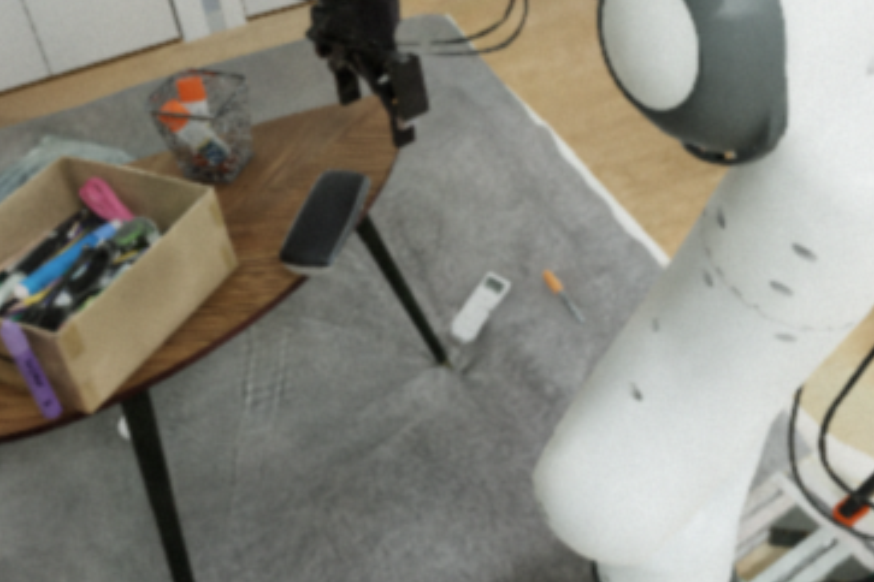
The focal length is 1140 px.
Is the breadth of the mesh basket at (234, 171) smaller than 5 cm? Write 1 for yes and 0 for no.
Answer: 0
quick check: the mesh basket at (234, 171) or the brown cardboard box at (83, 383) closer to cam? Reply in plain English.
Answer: That would be the brown cardboard box.
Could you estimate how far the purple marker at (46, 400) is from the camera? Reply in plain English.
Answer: 106.7 cm from the camera.
